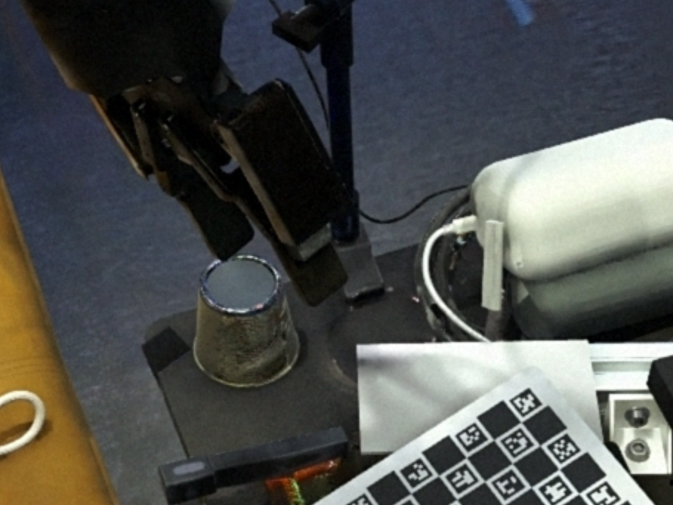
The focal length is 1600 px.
Input: What's the depth of the point at column 383, row 362 in this frame?
a) 102.4 cm
b) 73.1 cm
Output: a
Input: How far is the white rounded box @ column 607, row 237 from me, looking through this camera?
a) 207.5 cm
b) 105.7 cm
Output: b
Input: What's the depth to the point at column 406, row 356?
a) 144.3 cm
b) 102.7 cm
Output: b
Input: what's the real distance the white rounded box @ column 607, row 237 to the point at column 639, row 363
a) 8.6 cm
b) 0.8 cm
c) 1.8 cm
d) 3.9 cm
Output: a
Input: What is the depth value of the grey cup @ column 235, row 330?
a) 55.1 cm
b) 103.9 cm
Output: b
